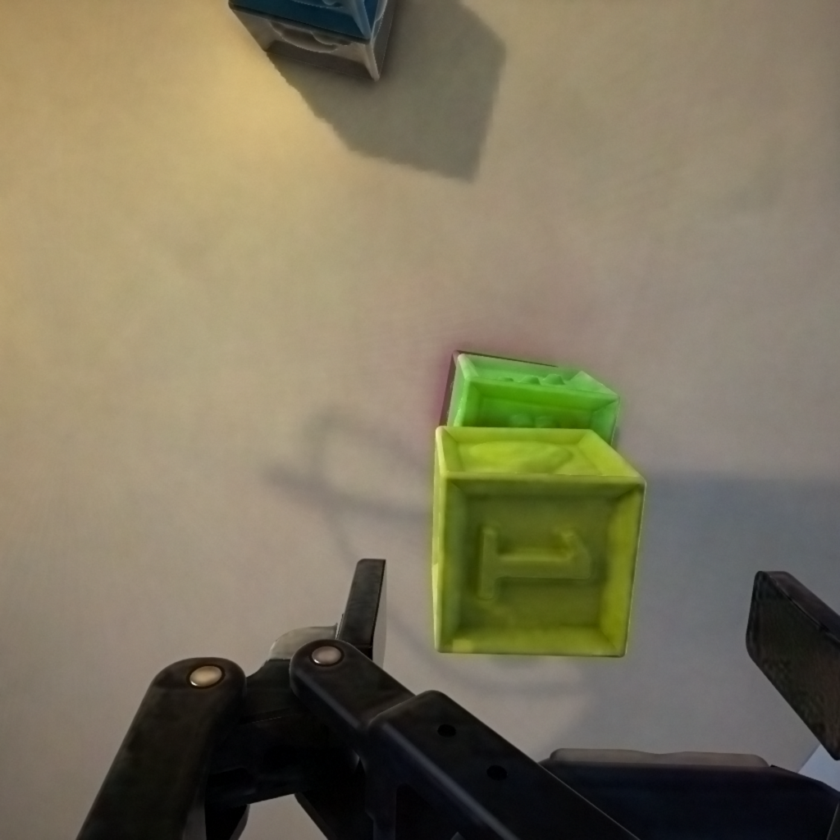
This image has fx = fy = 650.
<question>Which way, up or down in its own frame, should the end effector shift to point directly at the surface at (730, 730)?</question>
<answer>down</answer>
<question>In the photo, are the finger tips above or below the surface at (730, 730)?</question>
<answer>above</answer>
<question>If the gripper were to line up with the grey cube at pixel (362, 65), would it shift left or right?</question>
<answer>left</answer>
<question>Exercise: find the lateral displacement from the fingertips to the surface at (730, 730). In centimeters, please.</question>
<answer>14.1 cm to the right</answer>
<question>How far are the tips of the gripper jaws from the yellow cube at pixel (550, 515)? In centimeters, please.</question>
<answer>roughly 1.7 cm</answer>
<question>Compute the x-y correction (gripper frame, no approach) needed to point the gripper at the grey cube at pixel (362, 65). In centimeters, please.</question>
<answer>6.3 cm to the left and 16.4 cm up</answer>
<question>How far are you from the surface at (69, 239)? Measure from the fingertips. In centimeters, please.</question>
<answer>roughly 28.2 cm</answer>
